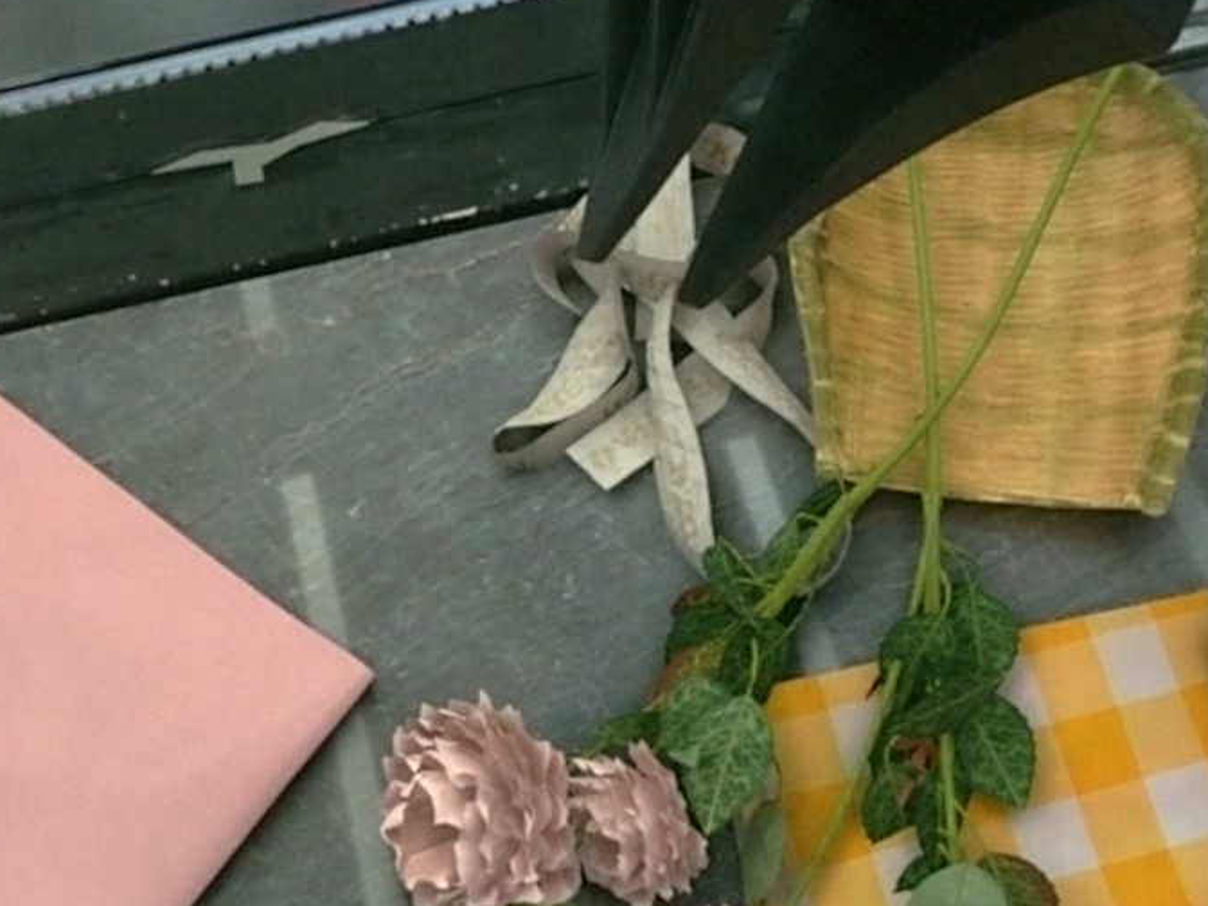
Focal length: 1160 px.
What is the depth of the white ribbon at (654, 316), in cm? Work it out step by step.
Actual size ≈ 13.1 cm
Edge pixels: (532, 247), (796, 398)
Apparent size = √((796 - 532)² + (398 - 247)²) = 304 px
Distance from the camera = focal length · actual size / apparent size = 1160 · 13.1 / 304 = 50.0 cm
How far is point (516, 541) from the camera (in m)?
0.466
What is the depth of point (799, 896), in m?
0.399
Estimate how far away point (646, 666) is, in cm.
44.6
